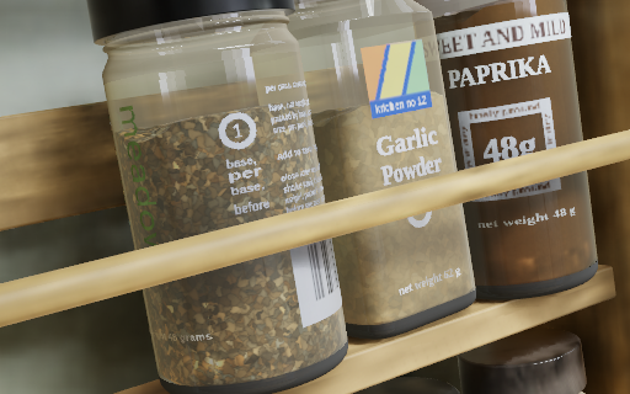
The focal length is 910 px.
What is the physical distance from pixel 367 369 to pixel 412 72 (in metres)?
0.079

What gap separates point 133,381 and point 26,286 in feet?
0.362

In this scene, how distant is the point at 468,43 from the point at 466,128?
0.023 m

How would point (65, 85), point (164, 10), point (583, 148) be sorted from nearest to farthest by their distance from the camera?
point (164, 10) < point (583, 148) < point (65, 85)

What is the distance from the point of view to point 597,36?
0.265 meters

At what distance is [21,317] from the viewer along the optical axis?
6.71 inches

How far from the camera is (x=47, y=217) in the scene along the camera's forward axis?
0.827 ft

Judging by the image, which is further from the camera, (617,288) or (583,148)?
(617,288)

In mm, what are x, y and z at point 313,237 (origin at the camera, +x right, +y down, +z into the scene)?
(0, 9, 201)

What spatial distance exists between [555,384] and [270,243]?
11.9 centimetres

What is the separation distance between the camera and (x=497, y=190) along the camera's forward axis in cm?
22.8

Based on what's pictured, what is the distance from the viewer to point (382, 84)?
23.3cm

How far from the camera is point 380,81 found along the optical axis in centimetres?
23.3

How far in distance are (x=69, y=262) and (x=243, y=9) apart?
0.344 feet

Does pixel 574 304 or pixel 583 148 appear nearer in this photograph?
pixel 583 148

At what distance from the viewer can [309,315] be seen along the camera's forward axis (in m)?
0.210

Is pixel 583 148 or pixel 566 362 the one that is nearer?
pixel 583 148

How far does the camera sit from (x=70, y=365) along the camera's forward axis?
26.5 cm

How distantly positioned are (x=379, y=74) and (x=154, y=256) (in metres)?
0.082

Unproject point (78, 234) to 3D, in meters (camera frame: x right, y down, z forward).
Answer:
(-0.069, 0.011, 0.265)

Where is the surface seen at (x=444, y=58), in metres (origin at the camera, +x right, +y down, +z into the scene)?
(0.036, -0.038, 0.251)

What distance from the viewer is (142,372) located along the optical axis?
0.904ft

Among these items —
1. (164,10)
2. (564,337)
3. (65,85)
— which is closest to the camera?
(164,10)
